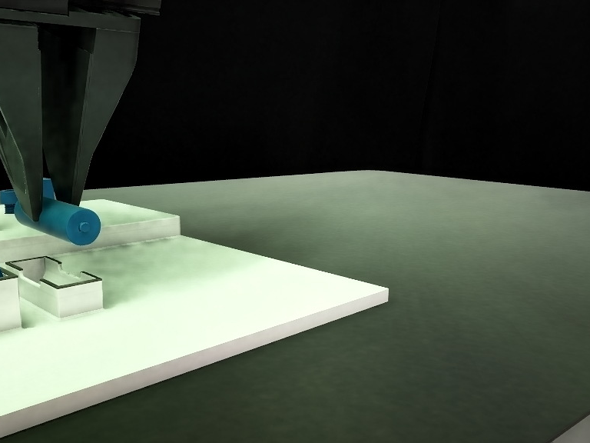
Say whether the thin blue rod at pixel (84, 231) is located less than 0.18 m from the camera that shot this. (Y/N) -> N
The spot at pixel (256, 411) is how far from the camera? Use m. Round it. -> roughly 0.17 m
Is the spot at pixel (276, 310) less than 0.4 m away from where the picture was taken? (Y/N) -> Y
